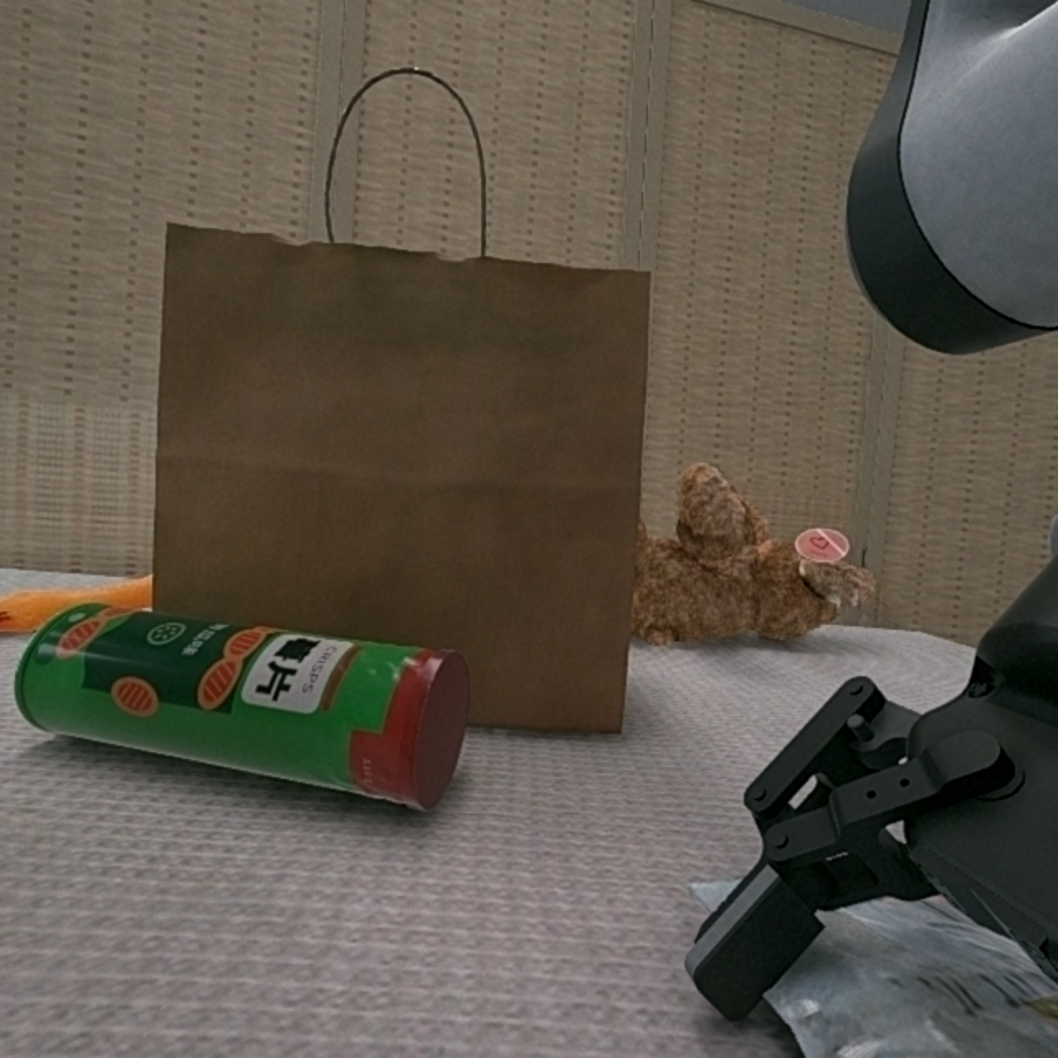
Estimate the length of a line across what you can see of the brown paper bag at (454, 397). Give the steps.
Actual size ≈ 28.6 cm
Endpoints: (158, 382), (644, 408)
Apparent size = √((644 - 158)² + (408 - 382)²) = 487 px
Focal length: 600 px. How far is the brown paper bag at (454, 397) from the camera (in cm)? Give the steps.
Distance = focal length × actual size / apparent size = 600 × 28.6 / 487 = 35.2 cm
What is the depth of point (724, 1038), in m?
0.16
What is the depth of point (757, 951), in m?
0.17
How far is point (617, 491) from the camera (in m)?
0.37
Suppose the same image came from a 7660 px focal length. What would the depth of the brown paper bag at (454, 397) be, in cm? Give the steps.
Distance = focal length × actual size / apparent size = 7660 × 28.6 / 487 = 449.8 cm
